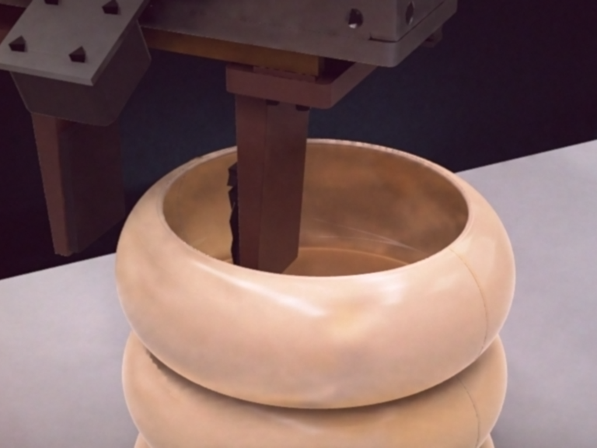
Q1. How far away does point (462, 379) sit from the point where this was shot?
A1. 0.362 m.

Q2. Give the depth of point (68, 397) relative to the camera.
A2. 0.464 m.

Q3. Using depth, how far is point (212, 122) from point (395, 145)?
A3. 0.256 m.

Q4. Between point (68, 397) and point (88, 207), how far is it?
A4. 0.092 m.

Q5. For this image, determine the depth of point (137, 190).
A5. 1.527 m.

